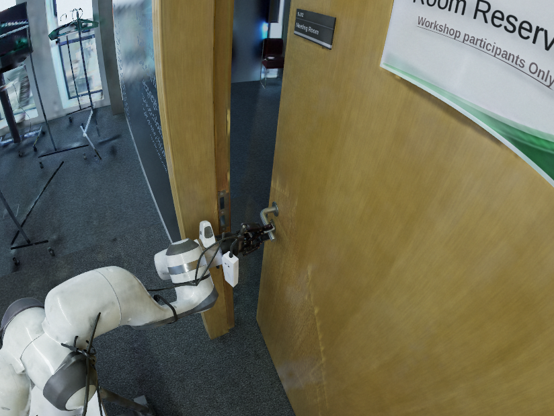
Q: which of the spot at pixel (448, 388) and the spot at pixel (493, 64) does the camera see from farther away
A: The spot at pixel (448, 388)
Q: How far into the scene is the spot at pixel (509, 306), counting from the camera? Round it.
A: Approximately 22 centimeters
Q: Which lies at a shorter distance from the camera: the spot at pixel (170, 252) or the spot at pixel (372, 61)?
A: The spot at pixel (372, 61)
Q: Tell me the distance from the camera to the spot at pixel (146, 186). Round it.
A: Approximately 238 centimeters
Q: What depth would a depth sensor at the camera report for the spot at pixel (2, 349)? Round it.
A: Approximately 25 centimeters
